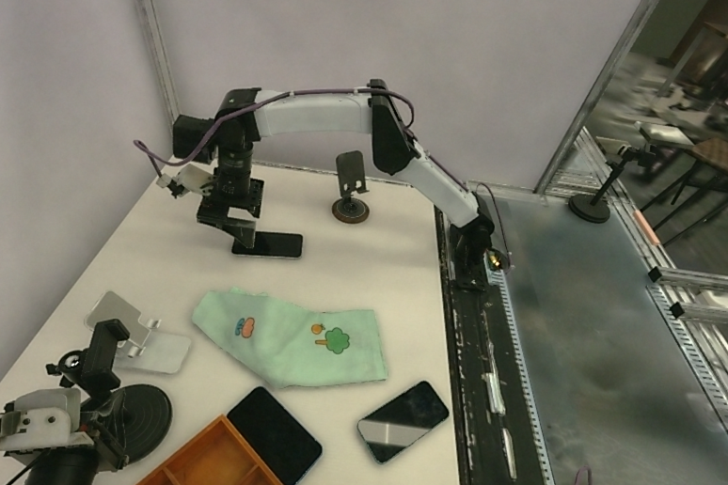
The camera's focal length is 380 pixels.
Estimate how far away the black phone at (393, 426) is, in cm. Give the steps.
Actual size: about 14.7 cm
Edge pixels: (366, 446), (438, 395)
Size in the image = sqrt((438 - 366)^2 + (446 - 395)^2) = 88 px
Depth = focal length * actual size / size in the image = 380 * 14.7 / 88 = 63.5 cm
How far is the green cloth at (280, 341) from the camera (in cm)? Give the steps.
Actual size: about 33.0 cm
Edge pixels: (198, 327), (384, 359)
Size in the image = sqrt((384 - 198)^2 + (359 - 327)^2) = 189 px
Depth = focal length * actual size / size in the image = 380 * 33.0 / 189 = 66.3 cm
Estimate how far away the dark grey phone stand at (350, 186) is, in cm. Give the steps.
Actual size: about 16.7 cm
Edge pixels: (350, 151), (350, 223)
Size in the image = 223 - 151 = 72 px
Depth = focal length * actual size / size in the image = 380 * 16.7 / 72 = 88.1 cm
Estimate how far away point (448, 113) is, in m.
0.960
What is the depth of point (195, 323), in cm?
66.0
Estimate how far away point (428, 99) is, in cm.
93.6
